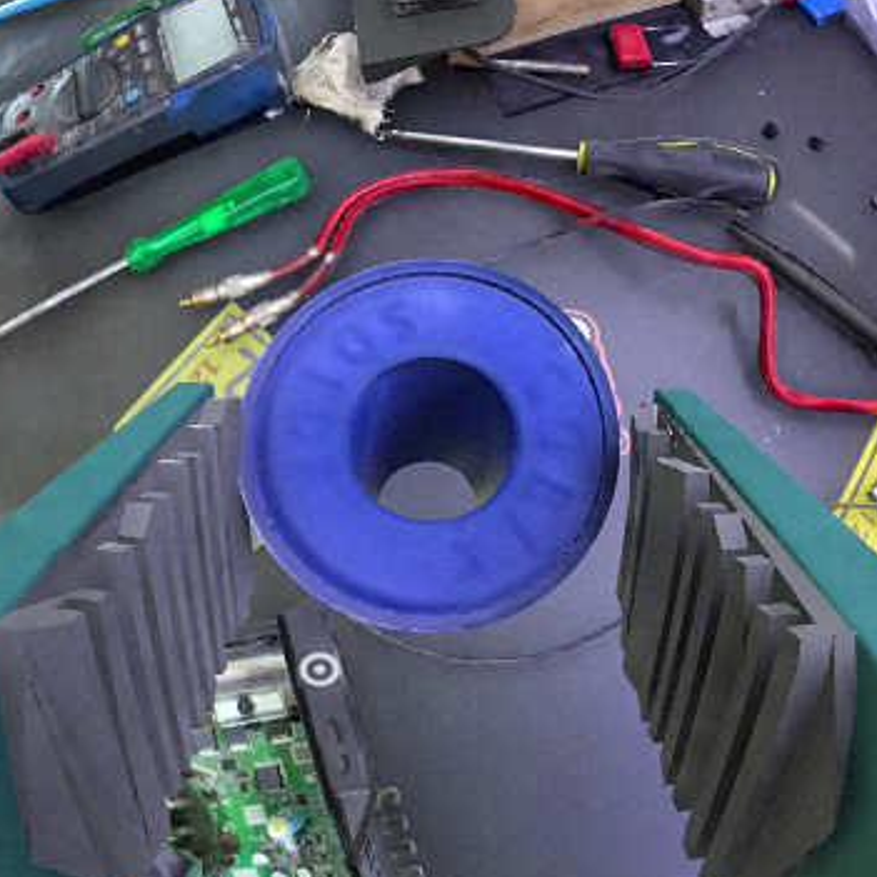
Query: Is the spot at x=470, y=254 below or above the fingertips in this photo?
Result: Above
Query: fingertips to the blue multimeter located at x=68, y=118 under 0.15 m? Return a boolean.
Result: False
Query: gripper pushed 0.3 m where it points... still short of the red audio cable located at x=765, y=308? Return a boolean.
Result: False
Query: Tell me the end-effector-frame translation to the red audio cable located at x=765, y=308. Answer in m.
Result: Right 0.130 m, down 0.020 m, forward 0.203 m
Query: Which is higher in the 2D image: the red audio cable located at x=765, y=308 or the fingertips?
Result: The red audio cable located at x=765, y=308
